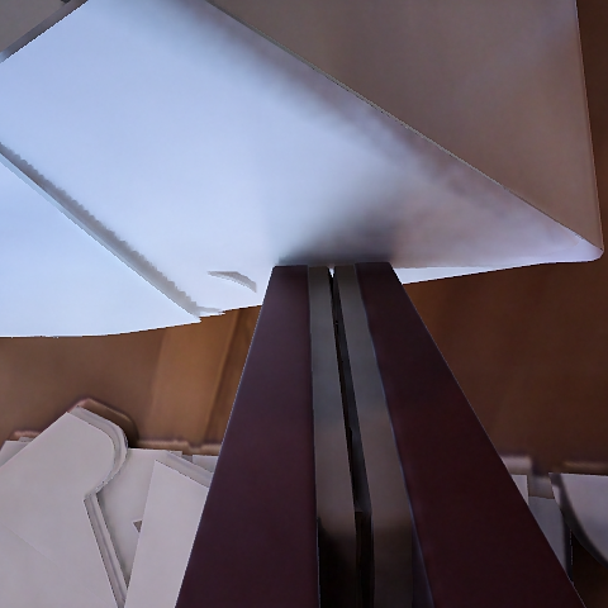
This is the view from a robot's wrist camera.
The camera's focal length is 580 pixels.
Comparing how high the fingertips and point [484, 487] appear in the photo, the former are higher.
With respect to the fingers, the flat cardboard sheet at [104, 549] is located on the left.
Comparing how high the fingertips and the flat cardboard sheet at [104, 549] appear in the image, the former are higher.
